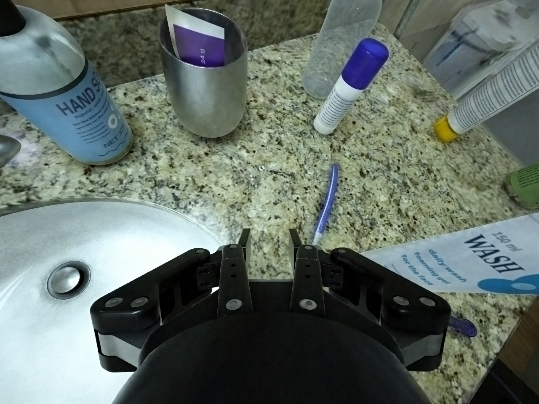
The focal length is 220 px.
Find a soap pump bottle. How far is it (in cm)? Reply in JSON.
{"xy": [65, 74], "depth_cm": 15.5}
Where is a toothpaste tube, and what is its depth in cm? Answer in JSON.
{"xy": [197, 34], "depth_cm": 16.3}
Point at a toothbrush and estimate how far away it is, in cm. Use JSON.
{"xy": [326, 211], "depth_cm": 26.8}
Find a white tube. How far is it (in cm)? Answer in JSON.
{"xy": [498, 93], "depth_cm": 29.6}
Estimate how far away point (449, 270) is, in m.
0.136
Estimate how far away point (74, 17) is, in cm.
21.2
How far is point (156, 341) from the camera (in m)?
0.067
